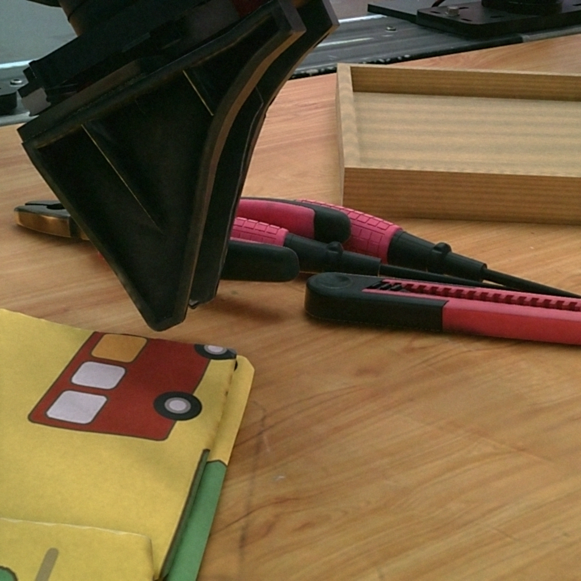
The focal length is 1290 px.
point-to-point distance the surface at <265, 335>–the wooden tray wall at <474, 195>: 175 mm
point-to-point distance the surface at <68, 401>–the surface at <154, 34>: 125 mm
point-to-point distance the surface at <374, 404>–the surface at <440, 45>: 624 mm
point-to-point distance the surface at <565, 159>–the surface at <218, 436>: 364 mm
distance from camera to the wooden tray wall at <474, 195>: 632 mm
